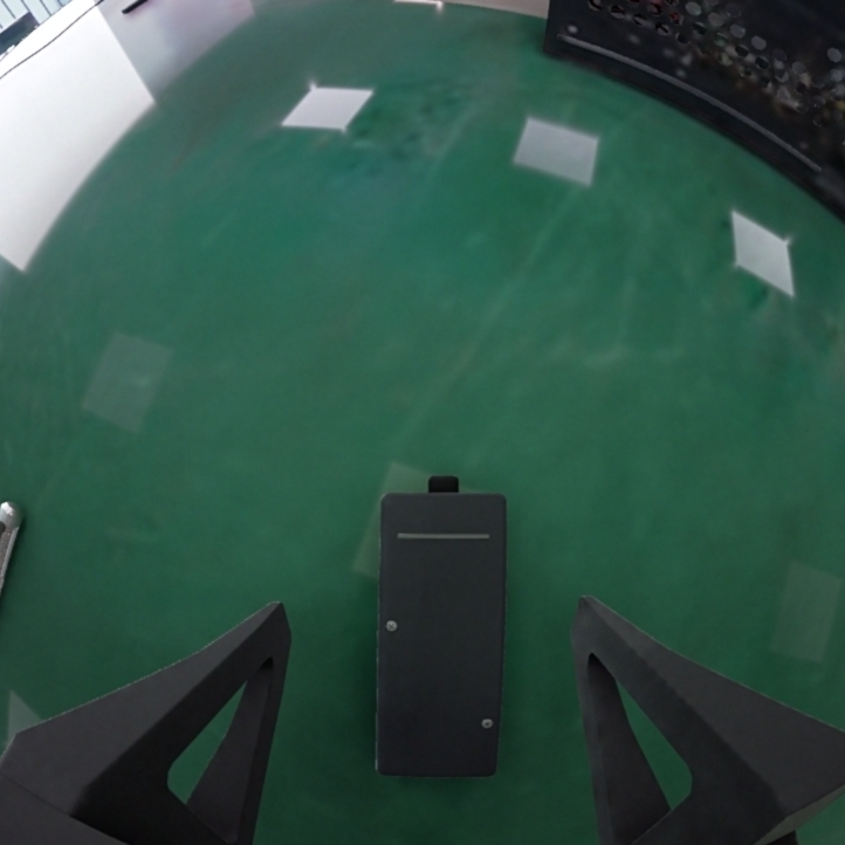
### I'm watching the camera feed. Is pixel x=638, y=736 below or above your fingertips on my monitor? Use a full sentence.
Pixel x=638, y=736 appears below the fingertips in the picture.

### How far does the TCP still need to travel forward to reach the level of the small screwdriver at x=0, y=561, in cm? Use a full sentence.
The forward offset of the small screwdriver at x=0, y=561 from the gripper's fingertips along the tool axis is 4.2 centimeters.

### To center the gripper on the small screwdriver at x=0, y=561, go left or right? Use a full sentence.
Measured against the claw, the small screwdriver at x=0, y=561 lies left.

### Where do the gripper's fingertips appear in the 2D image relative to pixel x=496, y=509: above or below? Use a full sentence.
In the 2D image, the gripper's fingertips are below pixel x=496, y=509.

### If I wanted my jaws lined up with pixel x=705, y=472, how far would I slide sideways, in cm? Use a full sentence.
The sideways correction needed to align the end effector with pixel x=705, y=472 is 13.0 centimeters right.

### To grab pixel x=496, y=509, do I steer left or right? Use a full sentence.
Measured against the claw, pixel x=496, y=509 lies right.

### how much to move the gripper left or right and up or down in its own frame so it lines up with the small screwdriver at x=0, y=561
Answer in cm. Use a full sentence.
To center the small screwdriver at x=0, y=561 on the tool axis, the gripper moves 24.7 centimeters left and 4.8 centimeters down.

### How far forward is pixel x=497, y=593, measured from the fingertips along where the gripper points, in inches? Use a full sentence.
The fingertips would draw even with pixel x=497, y=593 after a forward move of 1.1 inches.

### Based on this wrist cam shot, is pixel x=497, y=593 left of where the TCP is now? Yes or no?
No

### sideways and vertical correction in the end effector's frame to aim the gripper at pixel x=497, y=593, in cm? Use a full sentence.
The in-plane displacement from the gripper axis to pixel x=497, y=593 amounts to 2.3 centimeters right and 1.6 centimeters down.

